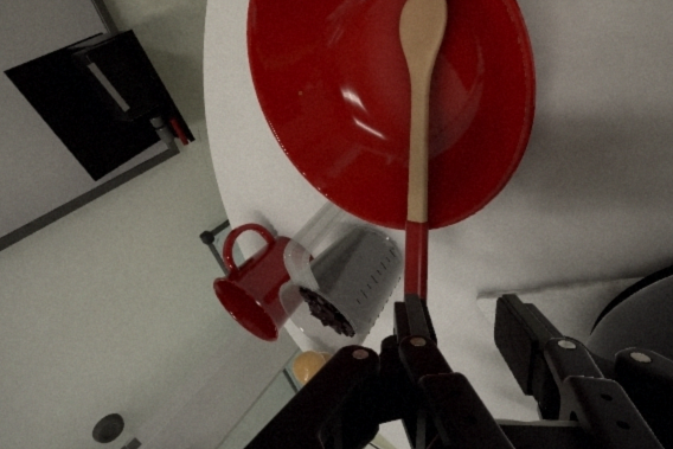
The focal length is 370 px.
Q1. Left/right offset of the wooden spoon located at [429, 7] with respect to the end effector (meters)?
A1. Left by 0.011 meters.

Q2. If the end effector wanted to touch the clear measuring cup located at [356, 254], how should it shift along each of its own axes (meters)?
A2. Left by 0.052 meters, then down by 0.015 meters, then forward by 0.136 meters.

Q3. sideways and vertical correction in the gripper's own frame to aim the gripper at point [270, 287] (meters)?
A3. Left by 0.142 meters, then down by 0.070 meters.

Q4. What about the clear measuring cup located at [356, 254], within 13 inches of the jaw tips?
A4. Yes.

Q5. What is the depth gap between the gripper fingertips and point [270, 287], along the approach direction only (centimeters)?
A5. 19.6 centimeters.

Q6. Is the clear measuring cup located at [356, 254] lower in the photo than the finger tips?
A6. No.

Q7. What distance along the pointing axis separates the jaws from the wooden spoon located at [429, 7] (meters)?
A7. 0.057 meters.

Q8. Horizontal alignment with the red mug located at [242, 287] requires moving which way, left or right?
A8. Left.

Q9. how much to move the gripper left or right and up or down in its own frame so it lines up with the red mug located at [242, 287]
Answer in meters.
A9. Left by 0.165 meters, then down by 0.065 meters.

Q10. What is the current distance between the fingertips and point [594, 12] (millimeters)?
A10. 147 millimeters.

